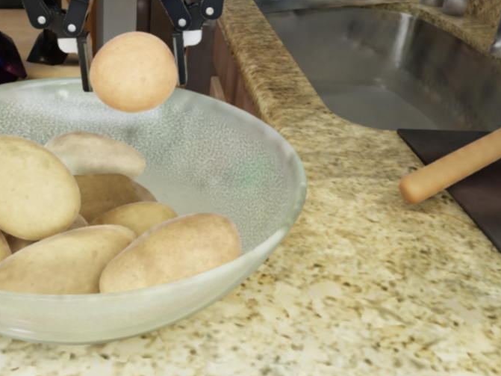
Side to side, the width of the round potato at pixel <142, 78> is about 5.7 cm.
Measured from the camera, the round potato at pixel <142, 78> is 37.8 cm away.
In terms of distance to the camera, between the orange-tan branched rod at pixel <473, 152> and the potato at pixel <26, 180> the larger belongs to the orange-tan branched rod.
